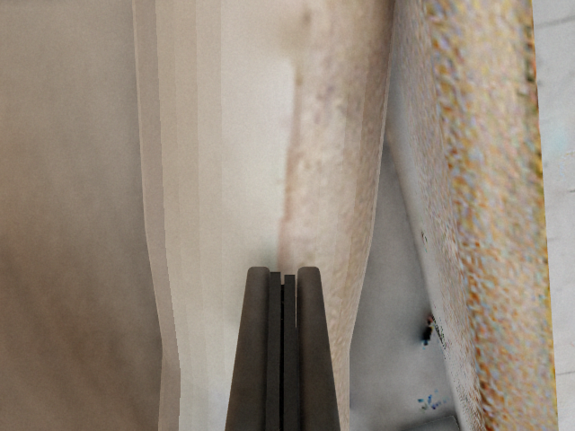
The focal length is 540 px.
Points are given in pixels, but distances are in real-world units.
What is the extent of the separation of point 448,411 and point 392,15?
0.482ft

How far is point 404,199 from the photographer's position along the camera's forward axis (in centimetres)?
16.4

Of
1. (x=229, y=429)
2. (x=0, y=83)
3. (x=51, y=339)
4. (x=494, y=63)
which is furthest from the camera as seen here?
(x=51, y=339)

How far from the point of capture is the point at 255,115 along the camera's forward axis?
0.10 meters

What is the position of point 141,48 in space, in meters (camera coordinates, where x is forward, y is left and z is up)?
(0.109, 0.030, 0.034)

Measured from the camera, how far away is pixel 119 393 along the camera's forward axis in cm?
19.3

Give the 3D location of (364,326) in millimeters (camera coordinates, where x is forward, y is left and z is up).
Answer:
(183, -26, -38)

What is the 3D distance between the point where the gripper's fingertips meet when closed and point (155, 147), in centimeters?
4.3

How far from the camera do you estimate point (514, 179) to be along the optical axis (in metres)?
0.11

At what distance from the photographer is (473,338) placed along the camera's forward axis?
0.393 ft

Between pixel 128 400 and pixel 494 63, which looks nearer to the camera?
pixel 494 63

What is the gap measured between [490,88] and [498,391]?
0.07m

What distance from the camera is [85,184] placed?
0.17 meters

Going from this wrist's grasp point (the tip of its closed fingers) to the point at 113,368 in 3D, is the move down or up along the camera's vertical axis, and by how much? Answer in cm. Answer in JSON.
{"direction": "down", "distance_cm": 3.5}

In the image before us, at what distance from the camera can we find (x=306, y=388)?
8.2cm

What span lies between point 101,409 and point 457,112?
164 millimetres

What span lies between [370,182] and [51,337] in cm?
12.8

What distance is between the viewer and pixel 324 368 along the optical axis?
0.08m

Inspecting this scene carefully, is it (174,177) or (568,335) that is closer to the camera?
(174,177)

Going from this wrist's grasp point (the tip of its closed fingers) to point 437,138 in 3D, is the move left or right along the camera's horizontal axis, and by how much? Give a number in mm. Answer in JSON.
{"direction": "right", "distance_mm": 31}

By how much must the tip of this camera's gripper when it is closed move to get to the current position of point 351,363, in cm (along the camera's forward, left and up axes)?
(8.0, -2.3, -3.3)

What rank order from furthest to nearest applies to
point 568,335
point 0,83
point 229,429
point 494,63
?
point 568,335, point 0,83, point 494,63, point 229,429

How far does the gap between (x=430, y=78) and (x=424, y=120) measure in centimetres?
1.3

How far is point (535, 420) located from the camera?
12.8 centimetres

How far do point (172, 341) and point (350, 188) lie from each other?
0.06m

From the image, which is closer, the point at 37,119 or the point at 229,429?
the point at 229,429

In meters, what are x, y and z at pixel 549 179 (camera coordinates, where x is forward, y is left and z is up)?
(1.000, -0.486, 0.068)
